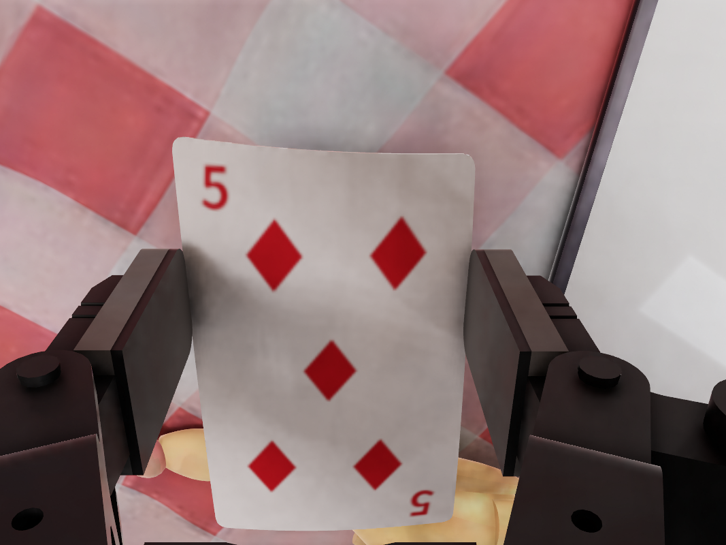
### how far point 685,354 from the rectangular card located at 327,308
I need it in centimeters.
My estimate is 12.6 cm.

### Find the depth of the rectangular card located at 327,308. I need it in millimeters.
Depth: 128 mm.

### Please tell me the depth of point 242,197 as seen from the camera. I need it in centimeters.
12.0 cm from the camera.

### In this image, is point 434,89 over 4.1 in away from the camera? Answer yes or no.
yes

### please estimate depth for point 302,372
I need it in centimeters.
Maybe 13.4 cm.

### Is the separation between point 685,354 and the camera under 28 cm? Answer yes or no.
yes

